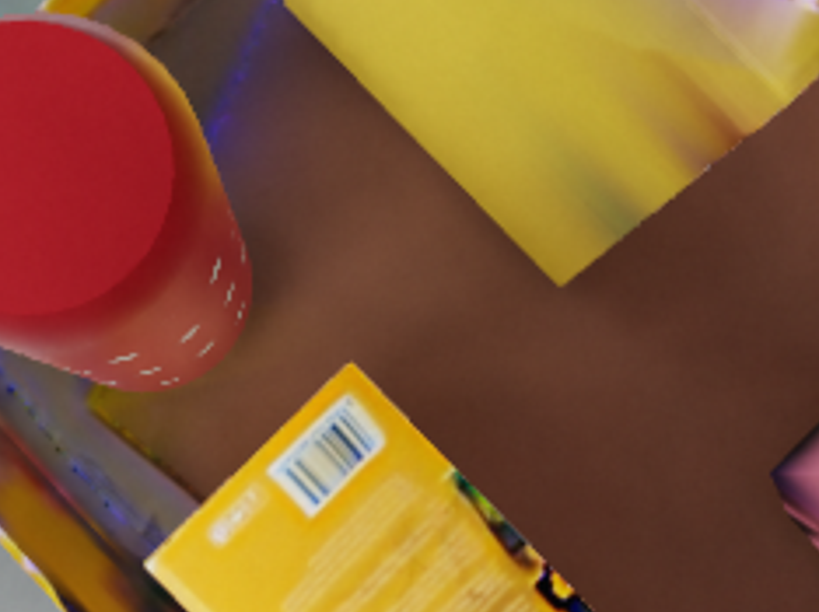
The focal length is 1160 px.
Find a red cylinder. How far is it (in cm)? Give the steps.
Location: (15, 120)
Endpoints: (14, 352), (129, 39)
Apparent size = √((129 − 14)² + (352 − 39)²) = 333 px
True size ≈ 5.6 cm
Distance from the camera = focal length × true size / apparent size = 1160 × 5.6 / 333 = 19.5 cm
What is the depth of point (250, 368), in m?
0.320
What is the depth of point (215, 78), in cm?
31.9
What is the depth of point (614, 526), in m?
0.324
